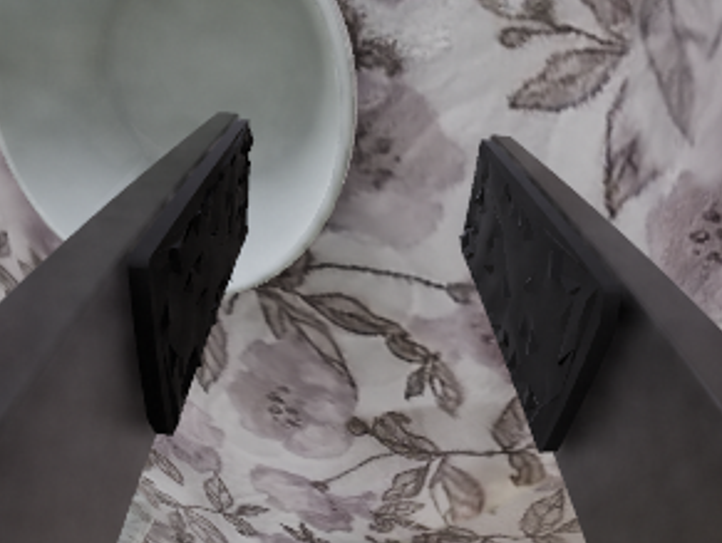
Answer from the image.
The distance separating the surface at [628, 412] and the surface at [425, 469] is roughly 219 mm.
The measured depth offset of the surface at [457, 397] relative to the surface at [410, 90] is 62 mm.
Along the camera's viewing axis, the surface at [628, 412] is 43 mm out.
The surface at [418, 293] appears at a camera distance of 191 mm.
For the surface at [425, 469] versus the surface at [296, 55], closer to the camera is the surface at [296, 55].
